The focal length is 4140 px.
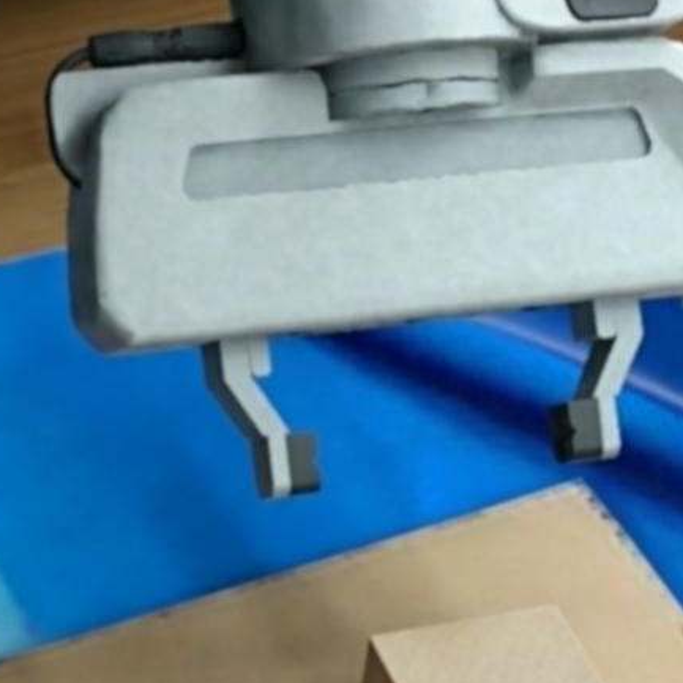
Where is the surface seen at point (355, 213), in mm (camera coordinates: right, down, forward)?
(4, -36, 1183)

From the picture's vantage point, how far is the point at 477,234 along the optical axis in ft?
3.916

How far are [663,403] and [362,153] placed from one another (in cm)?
22.1

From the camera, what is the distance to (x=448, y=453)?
4.469ft

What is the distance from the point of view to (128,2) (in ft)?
9.417

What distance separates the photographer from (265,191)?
1178 mm

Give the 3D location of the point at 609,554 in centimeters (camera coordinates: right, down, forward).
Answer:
(8.6, 6.8, 132.0)

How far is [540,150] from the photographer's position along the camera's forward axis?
3.953ft

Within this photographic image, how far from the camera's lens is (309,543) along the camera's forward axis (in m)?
1.319

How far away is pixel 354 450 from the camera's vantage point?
1358 millimetres

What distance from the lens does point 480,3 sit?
1175 millimetres

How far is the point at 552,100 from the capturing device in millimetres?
1202

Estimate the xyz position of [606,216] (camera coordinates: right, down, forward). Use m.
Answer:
(0.077, -0.036, 1.206)
